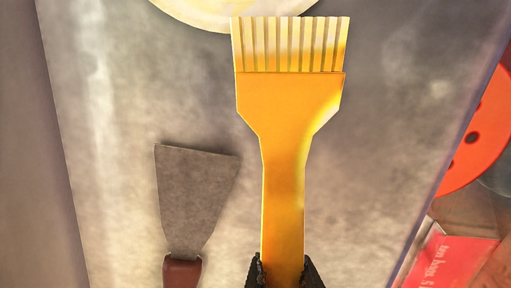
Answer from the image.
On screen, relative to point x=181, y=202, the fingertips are lower.
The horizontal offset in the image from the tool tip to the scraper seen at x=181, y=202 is 4.5 centimeters to the left.
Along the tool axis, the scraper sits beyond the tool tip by 3.5 centimeters.
